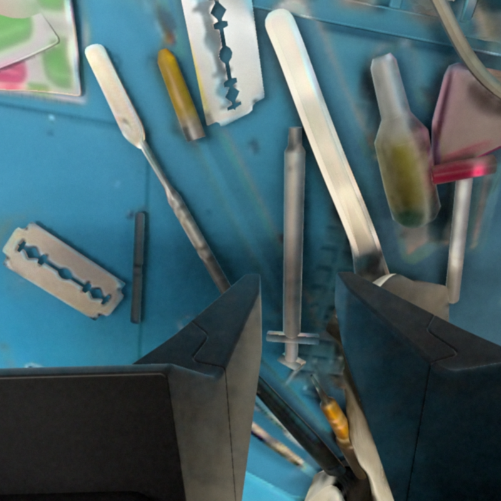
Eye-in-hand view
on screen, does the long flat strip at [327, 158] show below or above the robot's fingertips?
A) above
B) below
A
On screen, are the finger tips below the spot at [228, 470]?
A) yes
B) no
B
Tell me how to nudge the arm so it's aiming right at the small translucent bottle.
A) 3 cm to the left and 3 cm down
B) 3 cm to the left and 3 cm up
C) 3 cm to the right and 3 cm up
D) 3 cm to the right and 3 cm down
C
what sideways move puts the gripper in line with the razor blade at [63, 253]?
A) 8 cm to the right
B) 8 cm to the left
B
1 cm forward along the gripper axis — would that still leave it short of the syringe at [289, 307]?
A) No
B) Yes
B
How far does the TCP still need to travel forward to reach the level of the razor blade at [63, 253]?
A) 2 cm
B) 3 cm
B
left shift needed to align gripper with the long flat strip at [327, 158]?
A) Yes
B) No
B
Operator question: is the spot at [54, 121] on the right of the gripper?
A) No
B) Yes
A
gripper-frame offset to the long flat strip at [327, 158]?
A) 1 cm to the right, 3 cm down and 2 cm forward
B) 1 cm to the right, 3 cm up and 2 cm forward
B
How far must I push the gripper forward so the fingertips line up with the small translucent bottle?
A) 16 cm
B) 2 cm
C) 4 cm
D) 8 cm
B
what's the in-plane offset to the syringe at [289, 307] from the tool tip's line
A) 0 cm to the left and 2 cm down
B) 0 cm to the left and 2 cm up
A
